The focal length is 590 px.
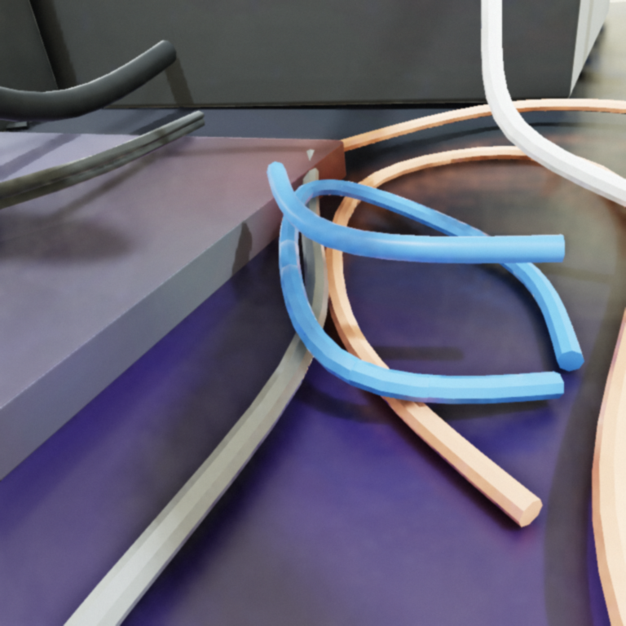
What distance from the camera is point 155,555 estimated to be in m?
0.100

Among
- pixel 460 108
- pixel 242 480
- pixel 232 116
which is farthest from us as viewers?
pixel 232 116

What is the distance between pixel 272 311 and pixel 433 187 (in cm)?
11.0

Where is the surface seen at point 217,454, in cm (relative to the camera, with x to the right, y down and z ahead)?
(-1.9, 2.8, 11.7)

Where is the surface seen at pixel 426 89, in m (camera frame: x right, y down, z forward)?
(0.068, -0.135, 0.356)

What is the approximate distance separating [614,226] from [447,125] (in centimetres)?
14.8

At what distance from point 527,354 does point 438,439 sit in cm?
4.4

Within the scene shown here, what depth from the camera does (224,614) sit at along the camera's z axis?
9.9 cm

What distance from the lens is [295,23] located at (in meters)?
0.370

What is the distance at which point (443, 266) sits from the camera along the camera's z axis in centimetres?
19.3

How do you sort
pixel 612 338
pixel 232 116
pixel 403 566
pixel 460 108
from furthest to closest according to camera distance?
pixel 232 116, pixel 460 108, pixel 612 338, pixel 403 566

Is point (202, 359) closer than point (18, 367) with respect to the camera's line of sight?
No

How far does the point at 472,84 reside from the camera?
1.127 ft

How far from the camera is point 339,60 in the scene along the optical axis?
370mm

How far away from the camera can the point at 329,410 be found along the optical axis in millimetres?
139

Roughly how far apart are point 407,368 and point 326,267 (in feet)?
0.150

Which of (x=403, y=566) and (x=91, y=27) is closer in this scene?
(x=403, y=566)

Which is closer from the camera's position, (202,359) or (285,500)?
(285,500)

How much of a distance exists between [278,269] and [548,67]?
0.219 m

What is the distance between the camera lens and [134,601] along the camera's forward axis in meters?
0.097

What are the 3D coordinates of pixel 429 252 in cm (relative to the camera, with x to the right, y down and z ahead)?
(2.5, -1.3, 12.6)

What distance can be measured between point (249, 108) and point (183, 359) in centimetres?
30.0

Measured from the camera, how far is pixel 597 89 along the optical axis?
360 mm
